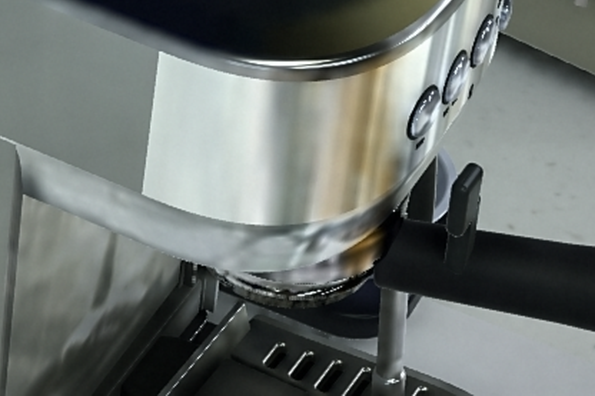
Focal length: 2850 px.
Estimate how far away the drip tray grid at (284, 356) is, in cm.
108.6
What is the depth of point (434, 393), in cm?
105.9
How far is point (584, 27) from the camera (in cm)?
125.6
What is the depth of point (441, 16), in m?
0.827
